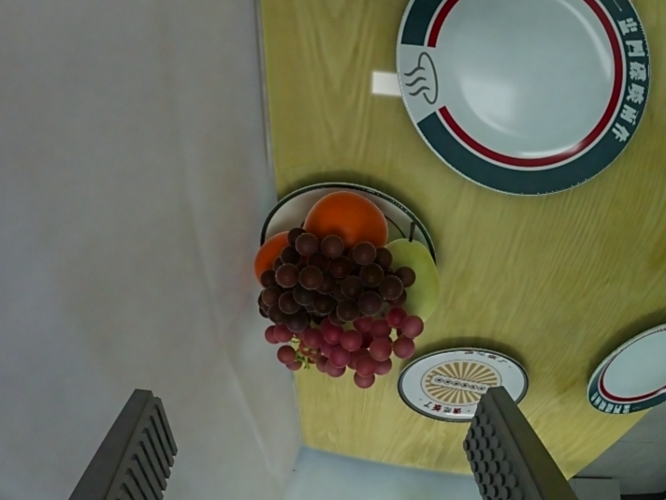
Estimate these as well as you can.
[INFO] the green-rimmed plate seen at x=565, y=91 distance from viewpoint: 0.245 meters
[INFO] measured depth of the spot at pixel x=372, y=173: 0.337 meters
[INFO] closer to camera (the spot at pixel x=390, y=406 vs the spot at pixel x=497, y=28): The spot at pixel x=497, y=28
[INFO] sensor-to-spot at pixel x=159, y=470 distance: 0.079 meters
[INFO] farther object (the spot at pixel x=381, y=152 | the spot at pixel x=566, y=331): The spot at pixel x=566, y=331
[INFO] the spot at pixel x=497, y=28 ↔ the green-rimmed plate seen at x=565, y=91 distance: 0.072 meters
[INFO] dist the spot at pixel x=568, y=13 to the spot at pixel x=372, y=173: 0.214 meters
